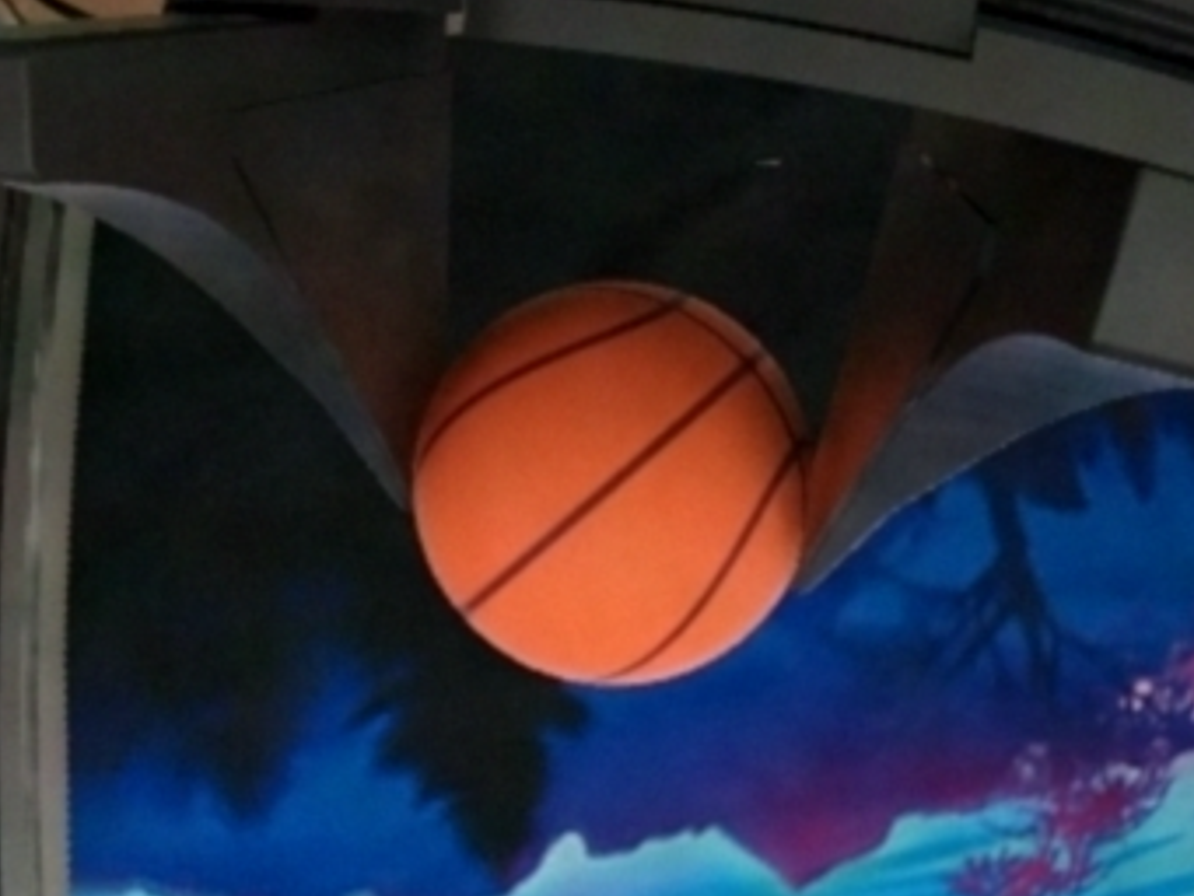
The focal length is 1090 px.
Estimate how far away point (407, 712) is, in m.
0.447
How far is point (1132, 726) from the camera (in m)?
0.392
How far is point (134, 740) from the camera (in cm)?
46.1
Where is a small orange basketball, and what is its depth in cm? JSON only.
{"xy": [607, 460], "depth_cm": 13.9}
